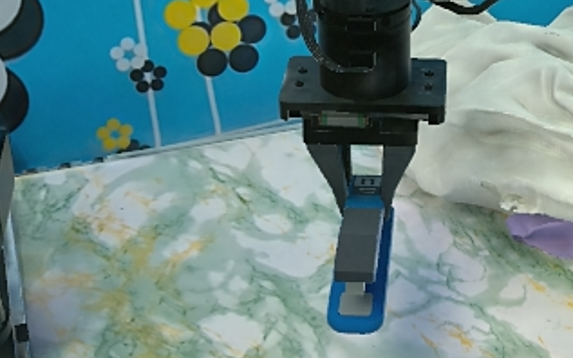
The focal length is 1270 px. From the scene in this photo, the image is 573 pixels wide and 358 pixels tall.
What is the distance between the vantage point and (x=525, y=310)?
898mm

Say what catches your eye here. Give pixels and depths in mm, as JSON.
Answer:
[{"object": "purple cloth", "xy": [546, 235], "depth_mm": 954}]

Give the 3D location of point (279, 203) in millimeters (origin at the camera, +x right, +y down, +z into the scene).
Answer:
(-6, 20, 1035)

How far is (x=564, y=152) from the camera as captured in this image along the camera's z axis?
36.57 inches

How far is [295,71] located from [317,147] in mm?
55

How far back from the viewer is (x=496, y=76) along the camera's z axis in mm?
1003

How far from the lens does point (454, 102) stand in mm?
1009

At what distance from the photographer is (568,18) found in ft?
3.718

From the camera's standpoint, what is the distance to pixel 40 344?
0.900 meters

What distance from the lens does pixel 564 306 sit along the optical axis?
0.899m

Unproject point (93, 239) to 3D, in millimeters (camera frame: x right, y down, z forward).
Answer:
(-151, 48, 1006)

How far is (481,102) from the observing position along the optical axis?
38.60 inches

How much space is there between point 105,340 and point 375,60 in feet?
0.966
